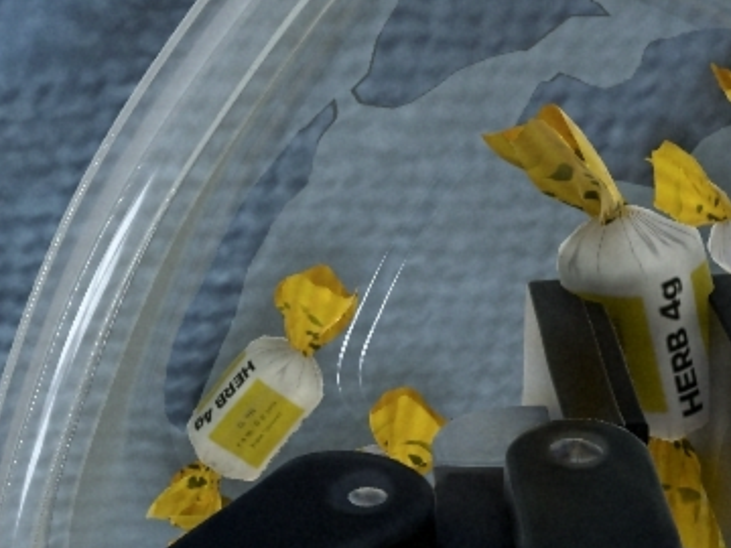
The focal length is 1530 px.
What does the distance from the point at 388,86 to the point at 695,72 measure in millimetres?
53

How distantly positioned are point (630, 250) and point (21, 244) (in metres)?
0.130

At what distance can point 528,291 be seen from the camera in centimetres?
16.5

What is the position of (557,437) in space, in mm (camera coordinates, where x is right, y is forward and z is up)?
(16, 128, -14)

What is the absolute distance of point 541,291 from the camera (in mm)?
164

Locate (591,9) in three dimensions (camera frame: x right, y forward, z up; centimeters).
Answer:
(3.8, 25.5, 4.4)

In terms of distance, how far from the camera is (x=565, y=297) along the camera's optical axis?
162mm

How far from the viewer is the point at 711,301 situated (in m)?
0.160

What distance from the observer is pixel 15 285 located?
0.845 ft

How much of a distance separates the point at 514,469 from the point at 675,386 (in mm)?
42

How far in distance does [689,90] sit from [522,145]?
0.109m

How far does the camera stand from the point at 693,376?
0.161 metres

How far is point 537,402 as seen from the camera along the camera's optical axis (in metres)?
0.155

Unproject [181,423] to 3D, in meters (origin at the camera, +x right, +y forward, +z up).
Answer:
(-0.032, 0.270, -0.026)

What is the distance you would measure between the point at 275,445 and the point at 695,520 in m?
0.106

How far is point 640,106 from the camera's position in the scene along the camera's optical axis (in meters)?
0.261

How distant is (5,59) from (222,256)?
49 millimetres

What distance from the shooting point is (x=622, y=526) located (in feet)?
0.375
